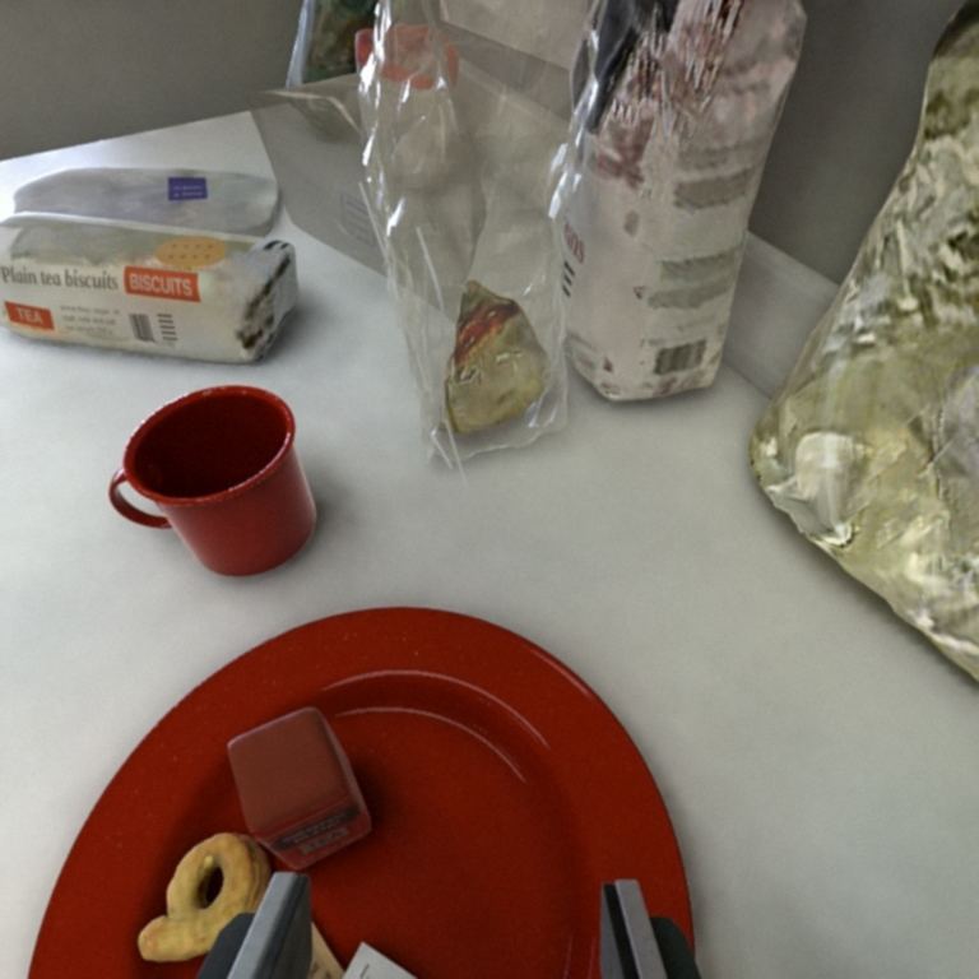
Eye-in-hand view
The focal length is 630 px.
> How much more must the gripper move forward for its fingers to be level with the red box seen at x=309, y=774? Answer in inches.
3.8
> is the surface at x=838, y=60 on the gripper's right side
Yep
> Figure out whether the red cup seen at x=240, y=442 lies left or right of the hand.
left
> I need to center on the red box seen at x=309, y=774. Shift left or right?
left
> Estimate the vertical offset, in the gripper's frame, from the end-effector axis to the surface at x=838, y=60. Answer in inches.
up 11.9
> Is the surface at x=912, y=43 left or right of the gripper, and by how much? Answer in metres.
right 0.219
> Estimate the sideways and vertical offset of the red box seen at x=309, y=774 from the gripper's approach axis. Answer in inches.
left 2.4, then down 1.1
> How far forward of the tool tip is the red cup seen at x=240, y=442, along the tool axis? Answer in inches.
10.8
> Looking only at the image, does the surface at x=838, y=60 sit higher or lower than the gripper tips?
Higher
